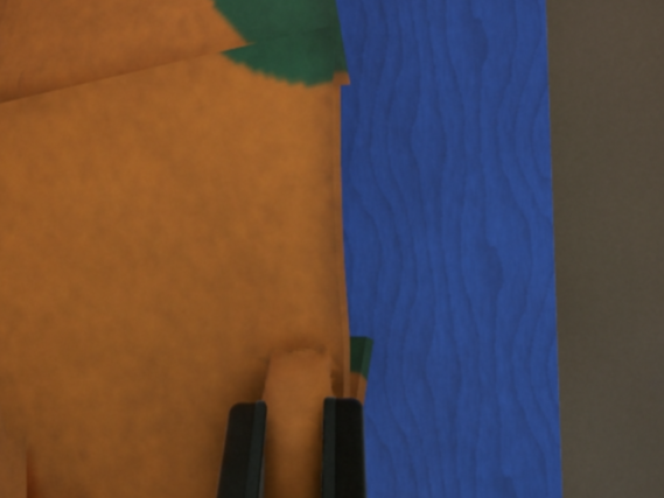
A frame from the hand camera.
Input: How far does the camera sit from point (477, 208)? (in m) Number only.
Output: 0.236
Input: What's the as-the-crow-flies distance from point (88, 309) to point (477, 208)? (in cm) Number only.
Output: 12.1
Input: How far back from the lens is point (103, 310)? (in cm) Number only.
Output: 15.0
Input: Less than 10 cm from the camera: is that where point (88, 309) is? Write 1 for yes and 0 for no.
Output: 0
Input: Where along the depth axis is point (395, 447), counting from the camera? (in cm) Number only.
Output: 23.5
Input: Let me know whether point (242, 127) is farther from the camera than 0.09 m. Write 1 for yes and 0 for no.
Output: 1
